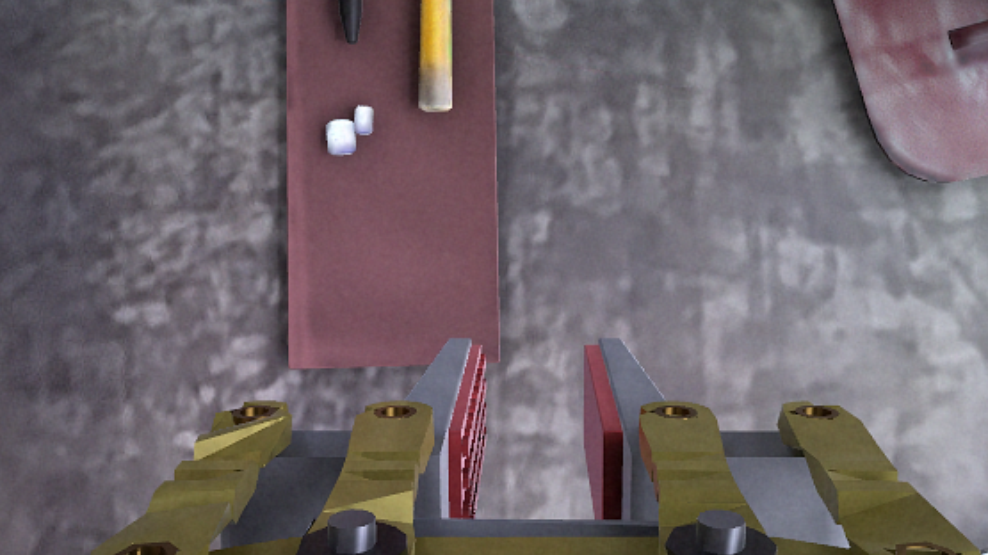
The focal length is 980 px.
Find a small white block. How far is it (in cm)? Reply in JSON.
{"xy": [335, 139], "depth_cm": 31.4}
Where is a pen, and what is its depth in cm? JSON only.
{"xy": [348, 9], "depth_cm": 31.4}
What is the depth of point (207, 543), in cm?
9.6
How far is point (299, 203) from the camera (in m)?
0.319
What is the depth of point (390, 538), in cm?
9.4
